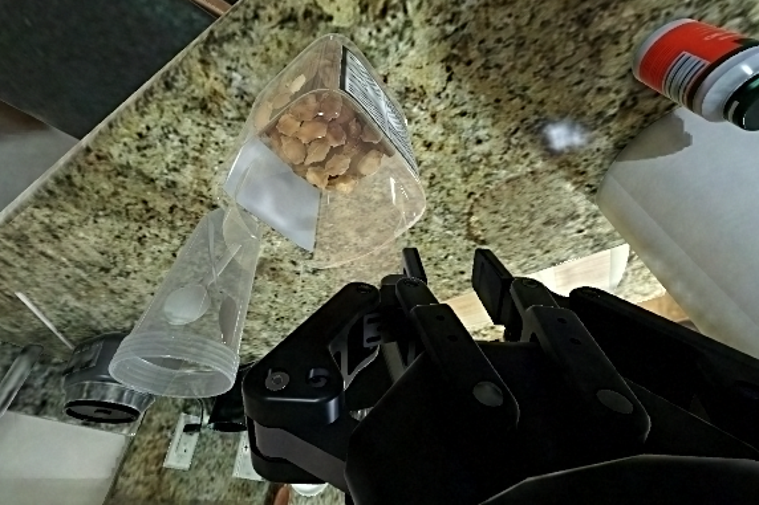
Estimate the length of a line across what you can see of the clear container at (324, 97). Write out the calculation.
True size: about 17.6 cm
Edges: (241, 265), (400, 106)
Size in the image = sqrt((400 - 241)^2 + (265 - 106)^2) = 225 px
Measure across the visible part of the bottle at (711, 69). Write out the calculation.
True size: about 6.4 cm
Edges: (697, 115), (724, 29)
Size in the image = sqrt((724 - 697)^2 + (115 - 29)^2) = 90 px
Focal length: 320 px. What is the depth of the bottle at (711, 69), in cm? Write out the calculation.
Depth = focal length * true size / size in the image = 320 * 6.4 / 90 = 22.8 cm
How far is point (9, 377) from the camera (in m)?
0.586
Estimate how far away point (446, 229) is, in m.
0.428
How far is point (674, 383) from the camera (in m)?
0.098
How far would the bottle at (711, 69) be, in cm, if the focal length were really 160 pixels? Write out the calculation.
Depth = focal length * true size / size in the image = 160 * 6.4 / 90 = 11.4 cm
